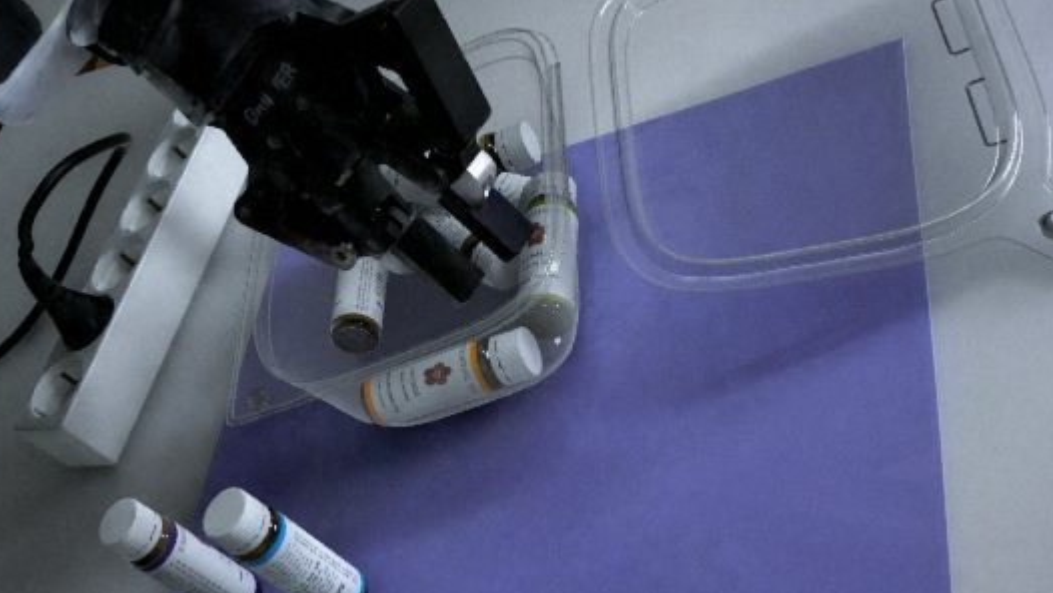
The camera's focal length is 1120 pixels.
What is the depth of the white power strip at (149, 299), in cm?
66.5
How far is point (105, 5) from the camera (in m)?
0.414
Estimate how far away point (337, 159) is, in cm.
44.2
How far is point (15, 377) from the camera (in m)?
0.727
